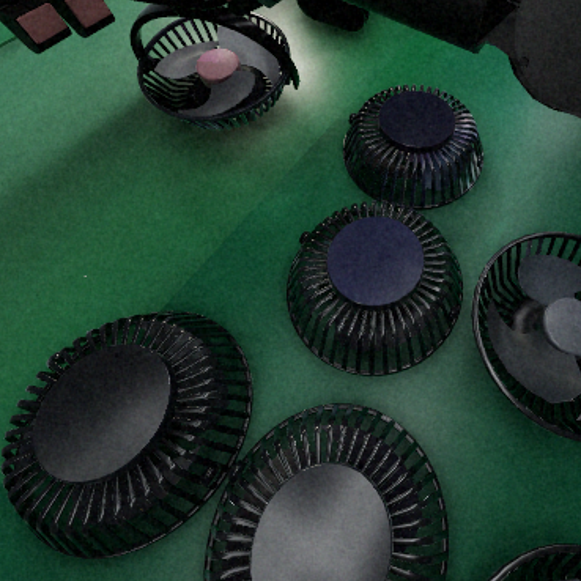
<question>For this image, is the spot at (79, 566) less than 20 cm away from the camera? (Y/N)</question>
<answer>N</answer>
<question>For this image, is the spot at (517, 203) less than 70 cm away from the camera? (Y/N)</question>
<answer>Y</answer>
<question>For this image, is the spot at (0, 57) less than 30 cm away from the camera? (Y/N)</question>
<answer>N</answer>
